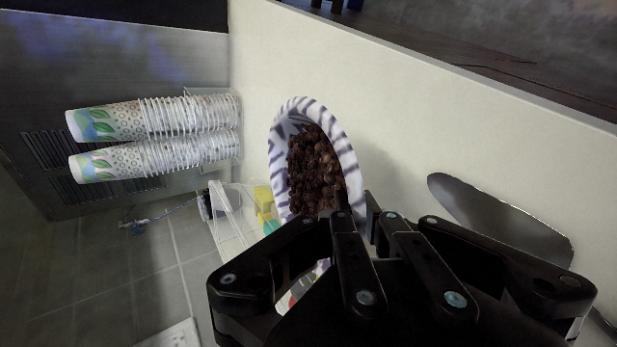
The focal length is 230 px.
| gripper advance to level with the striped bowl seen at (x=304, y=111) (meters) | 0.02 |
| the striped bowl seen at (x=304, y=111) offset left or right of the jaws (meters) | left by 0.03 |
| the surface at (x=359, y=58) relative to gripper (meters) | right by 0.02; up by 0.11; forward by 0.12 |
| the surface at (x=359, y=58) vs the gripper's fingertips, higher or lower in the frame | higher |
